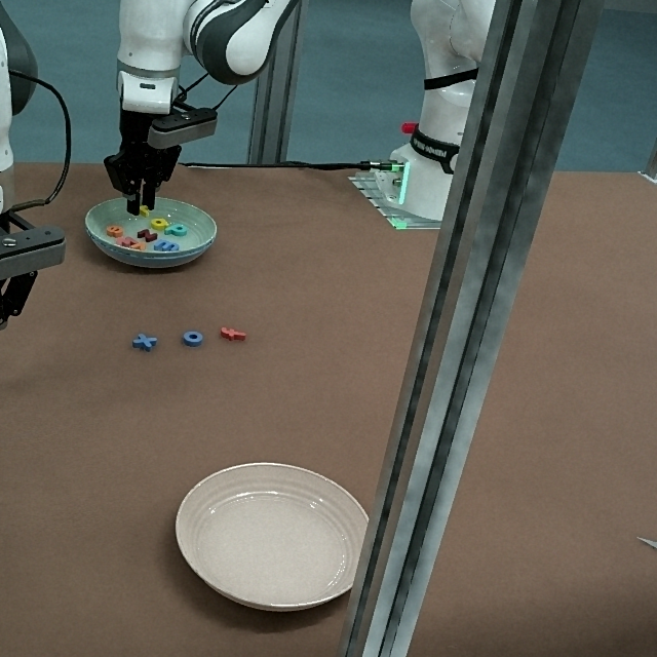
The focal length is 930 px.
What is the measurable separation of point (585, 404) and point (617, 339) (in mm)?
214

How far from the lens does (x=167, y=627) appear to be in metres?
0.834

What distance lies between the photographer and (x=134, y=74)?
1.278 m

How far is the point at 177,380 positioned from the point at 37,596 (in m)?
0.369

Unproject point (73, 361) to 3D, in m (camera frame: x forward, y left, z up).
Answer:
(1.152, 0.317, -0.041)

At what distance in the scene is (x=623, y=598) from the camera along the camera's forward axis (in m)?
0.955

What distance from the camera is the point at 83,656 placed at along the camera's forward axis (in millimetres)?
794

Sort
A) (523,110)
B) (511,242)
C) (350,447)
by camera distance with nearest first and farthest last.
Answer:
(523,110) → (511,242) → (350,447)

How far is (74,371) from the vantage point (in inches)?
44.72

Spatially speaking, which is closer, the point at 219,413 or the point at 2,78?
the point at 2,78

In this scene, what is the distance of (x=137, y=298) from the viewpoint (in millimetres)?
1303

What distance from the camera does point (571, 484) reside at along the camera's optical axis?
1.102 meters

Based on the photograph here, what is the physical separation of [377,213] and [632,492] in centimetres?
75.6

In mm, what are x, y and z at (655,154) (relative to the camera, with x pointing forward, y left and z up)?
(2065, -728, 387)

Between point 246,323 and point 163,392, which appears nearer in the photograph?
point 163,392

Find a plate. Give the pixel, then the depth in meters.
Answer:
(255, 514), 0.965 meters

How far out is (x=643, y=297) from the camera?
1.563m

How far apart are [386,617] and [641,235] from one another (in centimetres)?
130.5
